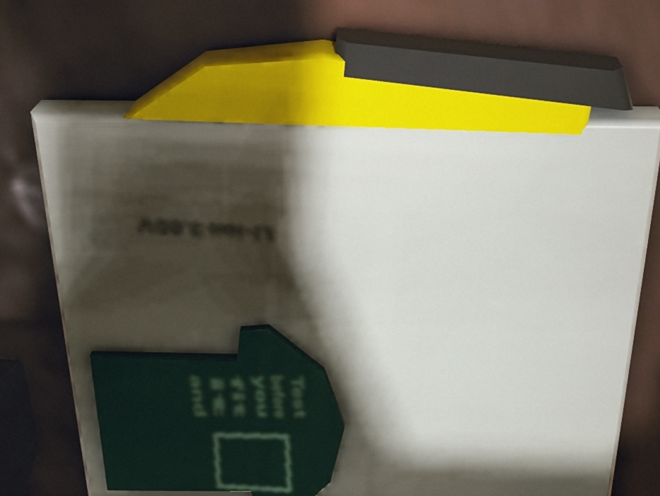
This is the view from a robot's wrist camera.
In the gripper frame, the vertical correction needed to align with the spot at x=344, y=65 is 4.0 cm up.
Laterally, the spot at x=344, y=65 lies away from the gripper tips by 0.6 cm left.
To line up with the spot at x=5, y=355, the gripper must shift left.
Looking down the gripper's axis, the fingertips are behind the spot at x=5, y=355 by 1.2 cm.
The spot at x=344, y=65 lies ahead of the gripper tips, along the gripper axis, by 1.0 cm.
